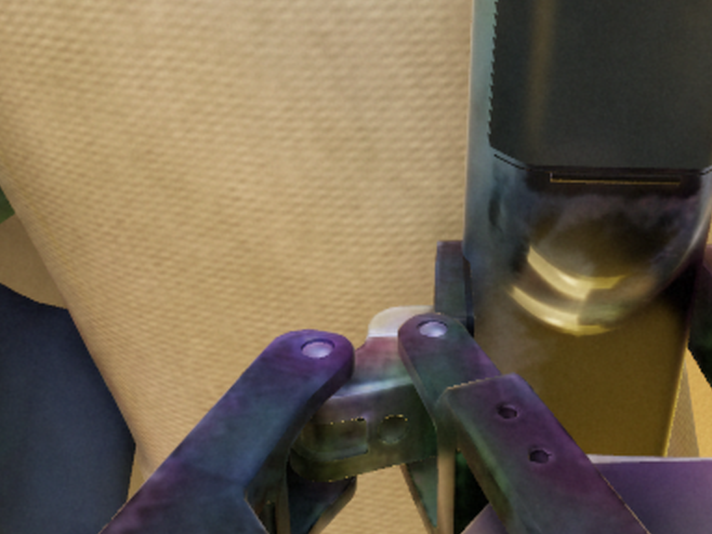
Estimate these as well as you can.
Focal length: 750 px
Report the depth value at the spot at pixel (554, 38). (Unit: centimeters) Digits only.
12
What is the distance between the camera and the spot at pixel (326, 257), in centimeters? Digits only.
23
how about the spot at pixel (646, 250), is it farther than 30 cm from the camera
nope
